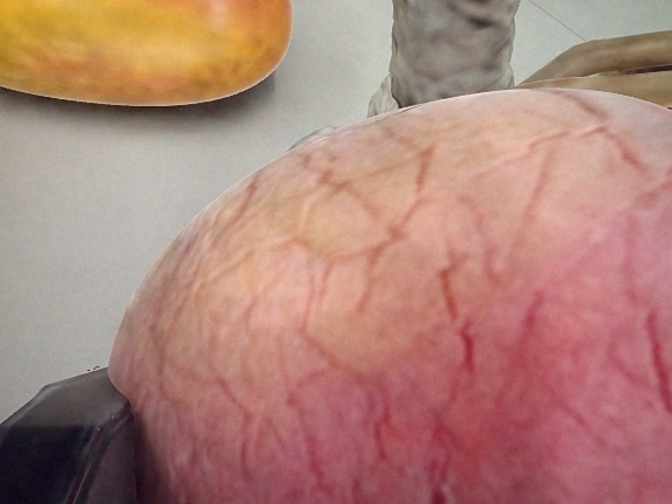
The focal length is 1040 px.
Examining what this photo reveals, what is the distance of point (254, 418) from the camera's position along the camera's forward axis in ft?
0.221

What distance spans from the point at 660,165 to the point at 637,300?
0.038 feet

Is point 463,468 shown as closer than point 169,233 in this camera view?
Yes

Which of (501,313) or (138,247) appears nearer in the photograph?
(501,313)

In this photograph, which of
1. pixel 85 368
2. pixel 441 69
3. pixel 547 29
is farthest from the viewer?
pixel 547 29

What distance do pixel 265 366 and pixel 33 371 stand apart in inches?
7.70

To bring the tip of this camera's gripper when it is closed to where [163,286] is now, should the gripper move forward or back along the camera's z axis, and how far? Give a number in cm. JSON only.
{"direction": "back", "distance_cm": 2.4}

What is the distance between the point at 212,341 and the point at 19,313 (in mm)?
202

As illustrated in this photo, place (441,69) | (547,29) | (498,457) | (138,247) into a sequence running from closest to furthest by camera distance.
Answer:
(498,457)
(441,69)
(138,247)
(547,29)

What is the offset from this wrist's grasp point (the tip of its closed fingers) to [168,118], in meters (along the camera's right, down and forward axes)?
(-0.060, -0.051, 0.201)

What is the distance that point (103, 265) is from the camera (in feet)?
0.885

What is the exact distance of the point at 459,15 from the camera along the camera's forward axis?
130 millimetres

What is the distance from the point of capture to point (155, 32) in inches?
10.74

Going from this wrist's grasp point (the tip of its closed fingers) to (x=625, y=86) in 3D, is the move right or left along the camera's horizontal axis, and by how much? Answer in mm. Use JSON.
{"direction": "right", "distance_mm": 32}

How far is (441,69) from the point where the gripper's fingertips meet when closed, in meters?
0.050

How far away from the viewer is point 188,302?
0.243 ft

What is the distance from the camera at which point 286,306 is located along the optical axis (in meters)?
0.068

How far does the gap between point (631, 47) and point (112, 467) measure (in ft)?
0.385

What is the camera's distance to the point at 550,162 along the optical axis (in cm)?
7.0

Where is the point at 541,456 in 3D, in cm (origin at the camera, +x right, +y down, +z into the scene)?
(1.2, 1.2, 6.2)

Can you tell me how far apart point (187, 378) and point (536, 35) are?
0.279 m

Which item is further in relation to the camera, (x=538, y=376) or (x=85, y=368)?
(x=85, y=368)

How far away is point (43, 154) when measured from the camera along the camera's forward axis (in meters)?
0.293

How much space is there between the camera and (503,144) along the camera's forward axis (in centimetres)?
7.1

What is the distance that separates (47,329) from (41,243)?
0.028m

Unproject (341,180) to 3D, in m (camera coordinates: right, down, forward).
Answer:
(0.000, -0.005, 0.072)

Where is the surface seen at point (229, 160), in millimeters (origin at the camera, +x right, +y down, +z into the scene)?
(-30, -26, 293)
